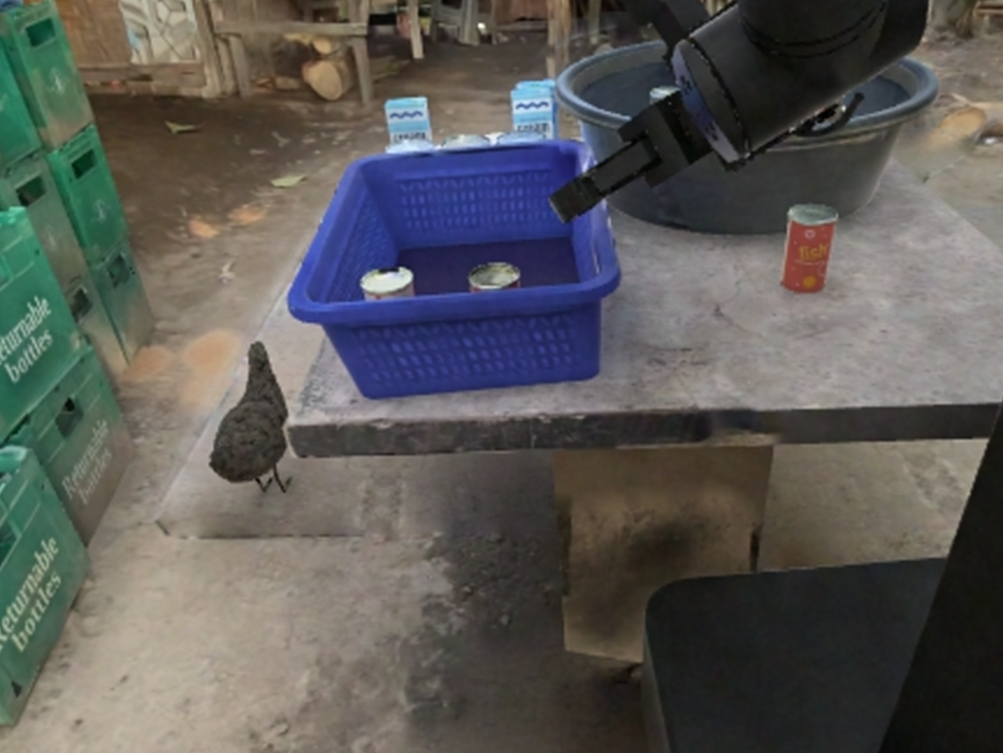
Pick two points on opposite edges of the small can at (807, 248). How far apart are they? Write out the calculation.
Actual size ≈ 10.0 cm
Opposite edges: (800, 294), (815, 204)
Size in the image = √((815 - 800)² + (294 - 204)²) = 91 px
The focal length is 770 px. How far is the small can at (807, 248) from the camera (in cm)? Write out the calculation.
Distance = focal length · actual size / size in the image = 770 · 10.0 / 91 = 84.6 cm
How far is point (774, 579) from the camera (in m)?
1.096
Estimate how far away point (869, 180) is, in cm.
99.8
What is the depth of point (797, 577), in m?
1.097
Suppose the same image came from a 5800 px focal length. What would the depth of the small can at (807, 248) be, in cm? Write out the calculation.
Distance = focal length · actual size / size in the image = 5800 · 10.0 / 91 = 637.4 cm
